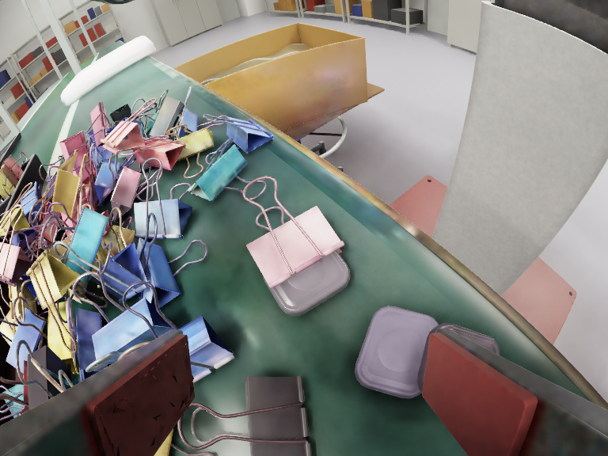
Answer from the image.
[request] What distance separates the blue binder clip at (199,334) from the camera (inches)?
[reply] The blue binder clip at (199,334) lies at roughly 5.3 inches from the camera.
[request] How far is the blue binder clip at (199,334) away from point (233,411) (inches)?
[reply] The segment joining the blue binder clip at (199,334) and point (233,411) has a length of 2.0 inches.
[request] Quick check: how far is point (560,115) from the pink binder clip at (285,247) (inches)?
[reply] Taking depth into account, point (560,115) and the pink binder clip at (285,247) are 9.1 inches apart.
[request] Estimate depth: the pink binder clip at (285,247). Report lengths in inches.
[reply] From the lens, the pink binder clip at (285,247) is about 6.8 inches away.
[request] am i right that point (252,356) is further from camera than point (257,220)
[reply] nope
[request] the depth at point (400,111) (inches)?
[reply] The image puts point (400,111) at a depth of 62.3 inches.
[request] What's the distance from my viewpoint to point (320,89) (inches)?
[reply] Seen from the camera, point (320,89) lies at a depth of 31.8 inches.
